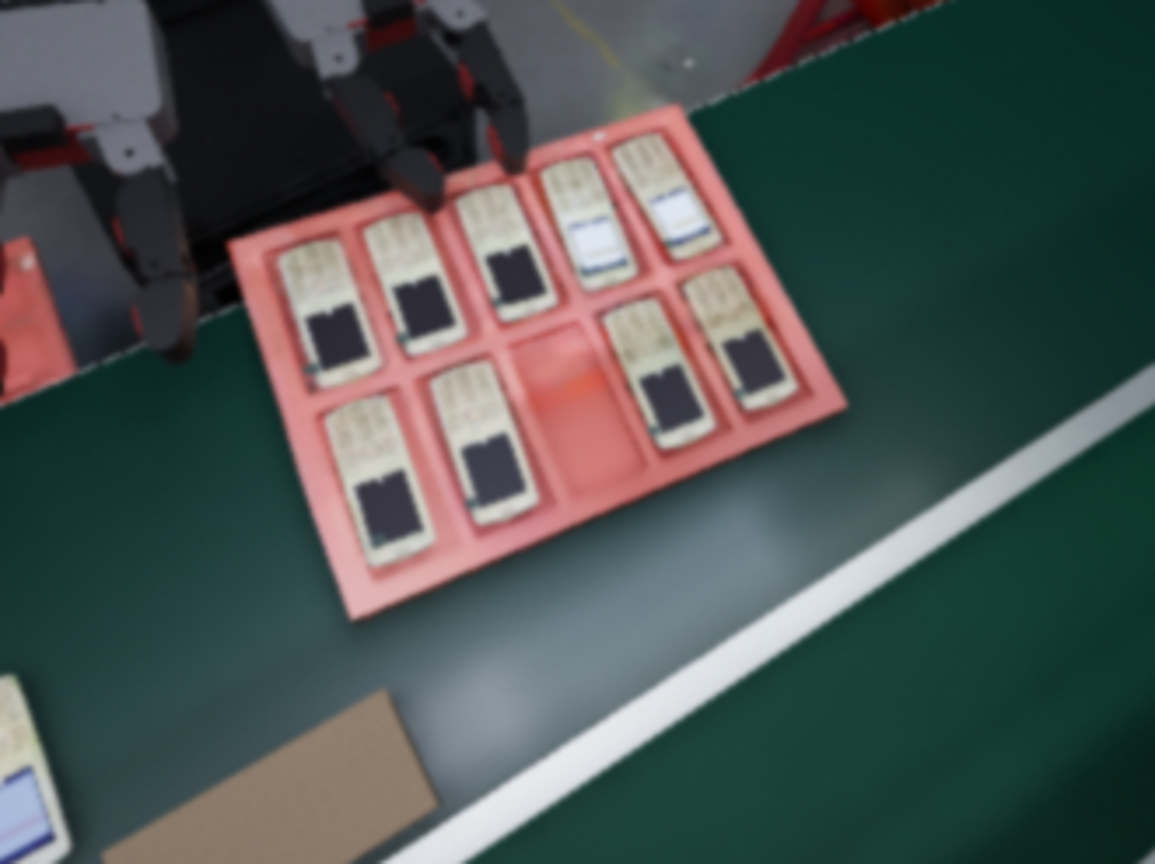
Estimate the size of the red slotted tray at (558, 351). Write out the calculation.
Actual size ≈ 44.0 cm
Edge pixels: (287, 435), (752, 236)
Apparent size = √((752 - 287)² + (435 - 236)²) = 506 px
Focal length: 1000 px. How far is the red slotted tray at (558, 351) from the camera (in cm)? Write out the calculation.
Distance from the camera = focal length × actual size / apparent size = 1000 × 44.0 / 506 = 87.0 cm
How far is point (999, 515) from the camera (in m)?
0.874
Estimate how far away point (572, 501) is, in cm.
80.4
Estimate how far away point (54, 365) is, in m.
1.117
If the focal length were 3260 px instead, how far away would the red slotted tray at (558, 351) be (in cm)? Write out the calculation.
Distance from the camera = focal length × actual size / apparent size = 3260 × 44.0 / 506 = 283.5 cm
